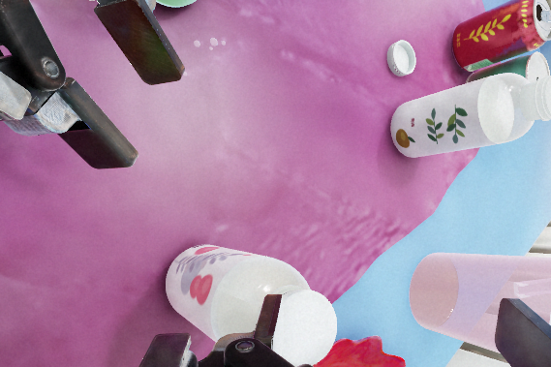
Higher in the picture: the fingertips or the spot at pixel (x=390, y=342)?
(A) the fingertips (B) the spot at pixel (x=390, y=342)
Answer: (A)
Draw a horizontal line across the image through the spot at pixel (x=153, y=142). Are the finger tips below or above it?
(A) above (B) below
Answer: (B)
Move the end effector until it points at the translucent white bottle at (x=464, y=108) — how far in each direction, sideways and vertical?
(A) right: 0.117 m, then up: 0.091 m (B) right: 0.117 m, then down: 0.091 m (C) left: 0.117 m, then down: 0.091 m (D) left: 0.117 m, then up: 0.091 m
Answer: (A)
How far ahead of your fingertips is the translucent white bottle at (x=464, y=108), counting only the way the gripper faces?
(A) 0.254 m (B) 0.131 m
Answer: (A)
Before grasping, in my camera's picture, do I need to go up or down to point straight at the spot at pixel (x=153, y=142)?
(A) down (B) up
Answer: (B)
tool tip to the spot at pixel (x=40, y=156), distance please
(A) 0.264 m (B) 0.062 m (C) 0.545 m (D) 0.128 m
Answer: (A)
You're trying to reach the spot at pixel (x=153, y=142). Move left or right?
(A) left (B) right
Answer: (A)
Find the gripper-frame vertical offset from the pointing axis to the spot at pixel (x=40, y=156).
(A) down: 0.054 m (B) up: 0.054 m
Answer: (B)
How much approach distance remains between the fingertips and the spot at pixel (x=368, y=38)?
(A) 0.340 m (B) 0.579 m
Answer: (A)
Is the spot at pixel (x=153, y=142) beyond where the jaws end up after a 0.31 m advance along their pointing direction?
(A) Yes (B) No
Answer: (B)
